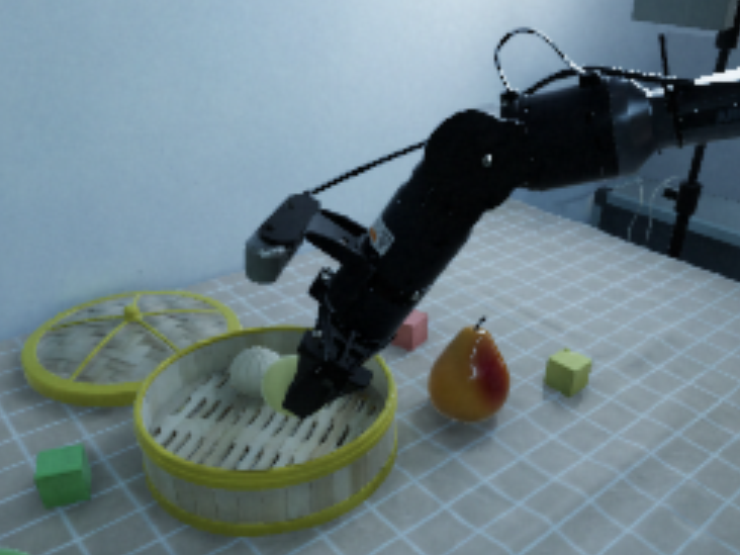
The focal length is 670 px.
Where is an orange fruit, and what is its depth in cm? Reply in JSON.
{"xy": [474, 392], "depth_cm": 62.6}
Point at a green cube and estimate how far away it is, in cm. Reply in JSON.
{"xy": [56, 465], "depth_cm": 53.5}
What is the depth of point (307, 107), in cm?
89.1
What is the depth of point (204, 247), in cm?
87.2
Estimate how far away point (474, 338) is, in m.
0.632
